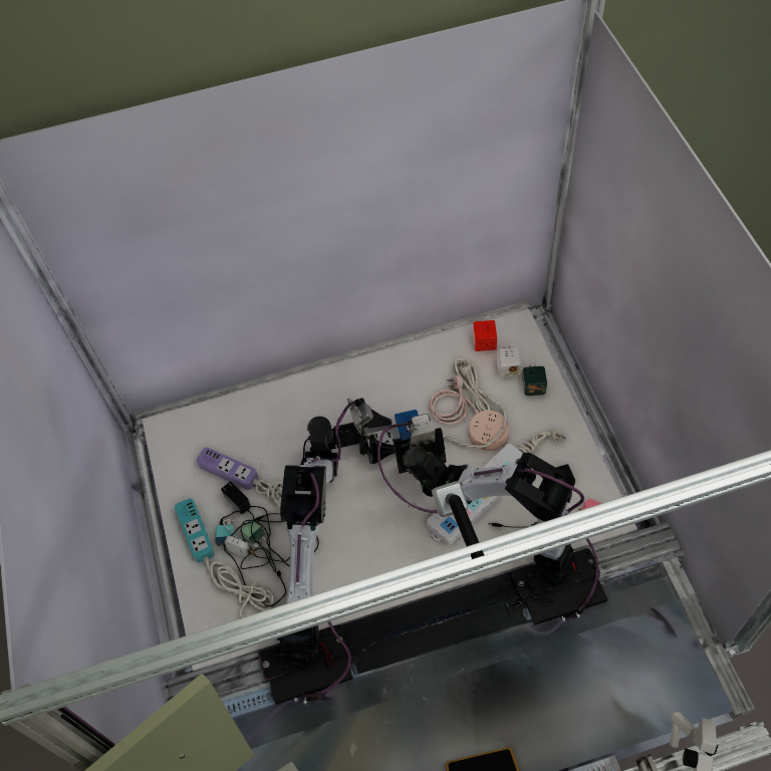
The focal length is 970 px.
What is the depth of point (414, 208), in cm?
230.5
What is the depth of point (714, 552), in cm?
211.2
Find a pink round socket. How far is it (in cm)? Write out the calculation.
Location: (488, 426)
Edge pixels: (469, 427), (500, 429)
Size in pixels = sqrt((500 - 469)**2 + (429 - 427)**2) = 31 px
True size ~ 8.1 cm
Distance = focal length * true size / size in pixels = 970 * 8.1 / 31 = 253.5 cm
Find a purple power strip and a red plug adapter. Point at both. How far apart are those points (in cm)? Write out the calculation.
Purple power strip: pixel (214, 462), depth ~ 245.8 cm
Red plug adapter: pixel (480, 329), depth ~ 259.8 cm
Difference in the image plane ~ 77.2 cm
Depth difference = 259.8 - 245.8 = 14.0 cm
Straight-line distance = sqrt(difference in the image plane**2 + depth difference**2) = sqrt(77.2**2 + 14.0**2) = 78.5 cm
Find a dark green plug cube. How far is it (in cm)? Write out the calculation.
Location: (537, 376)
Edge pixels: (534, 364), (534, 395)
Size in pixels = 395 - 364 = 31 px
True size ~ 8.0 cm
Distance = focal length * true size / size in pixels = 970 * 8.0 / 31 = 250.3 cm
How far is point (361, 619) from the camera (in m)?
2.25
